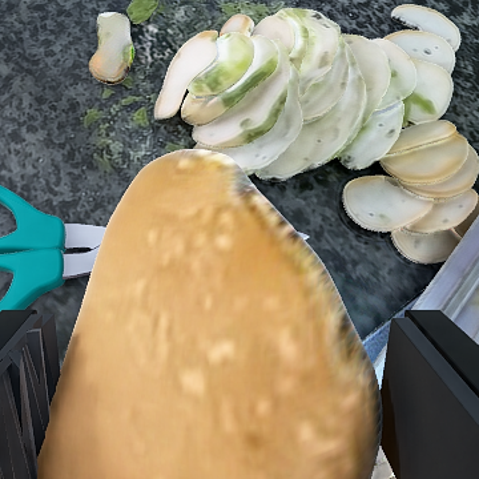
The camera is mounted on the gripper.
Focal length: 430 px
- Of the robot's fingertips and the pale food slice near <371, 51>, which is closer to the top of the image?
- The pale food slice near <371, 51> is nearer the top of the image than the robot's fingertips.
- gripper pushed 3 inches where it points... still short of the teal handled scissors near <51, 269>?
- yep
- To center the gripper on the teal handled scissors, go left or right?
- Measured against the claw, the teal handled scissors lie left.
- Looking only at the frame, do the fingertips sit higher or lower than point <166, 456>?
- In the frame, the fingertips appear higher than point <166, 456>.
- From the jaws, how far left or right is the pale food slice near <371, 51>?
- Measured sideways from the fingers, the position of the pale food slice near <371, 51> is 4 inches to the right.
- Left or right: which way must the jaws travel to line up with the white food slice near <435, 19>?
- Aligning the TCP with the white food slice near <435, 19> requires a shift to the right.
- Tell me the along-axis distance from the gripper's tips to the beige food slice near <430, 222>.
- Measured along the approach axis, the fingertips are short of the beige food slice near <430, 222> by 6 inches.
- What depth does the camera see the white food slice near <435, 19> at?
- Seen from the camera, the white food slice near <435, 19> lies at a depth of 12 inches.
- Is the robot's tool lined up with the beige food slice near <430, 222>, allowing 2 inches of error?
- nope
